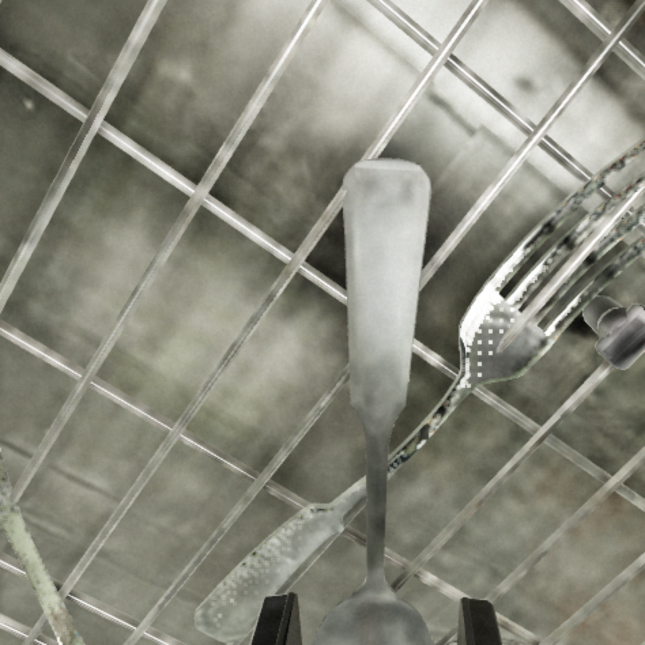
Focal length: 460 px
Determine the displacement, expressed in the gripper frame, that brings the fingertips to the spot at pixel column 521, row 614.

The hand-frame displacement from the fingertips to the spot at pixel column 521, row 614 is 54 millimeters to the right, 81 millimeters down and 63 millimeters forward.

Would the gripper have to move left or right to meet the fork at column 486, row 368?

With the gripper as reference, the fork at column 486, row 368 sits to the right.

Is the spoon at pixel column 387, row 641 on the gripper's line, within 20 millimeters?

No

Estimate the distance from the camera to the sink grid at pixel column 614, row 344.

From the viewpoint of this photo, the sink grid is 116 millimeters away.

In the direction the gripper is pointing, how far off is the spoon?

Measured along the approach axis, the fingertips are short of the spoon by 32 millimeters.

